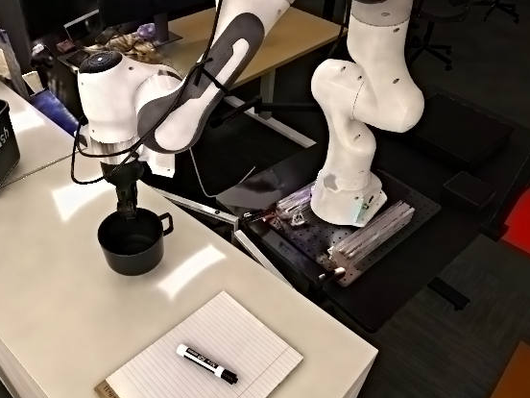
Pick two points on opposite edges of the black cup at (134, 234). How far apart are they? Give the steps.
Physical span ≈ 14.2 cm
Edges: (127, 275), (139, 207)
Span in pixels = √((139 - 127)² + (275 - 207)²) = 69 px
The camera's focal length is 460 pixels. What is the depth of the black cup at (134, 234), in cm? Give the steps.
Depth = focal length · physical span / span in pixels = 460 · 14.2 / 69 = 94.7 cm
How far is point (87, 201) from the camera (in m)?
1.107
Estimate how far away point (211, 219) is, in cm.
123.9
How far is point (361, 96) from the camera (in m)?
0.958
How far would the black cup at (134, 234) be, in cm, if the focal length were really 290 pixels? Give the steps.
Depth = focal length · physical span / span in pixels = 290 · 14.2 / 69 = 59.7 cm
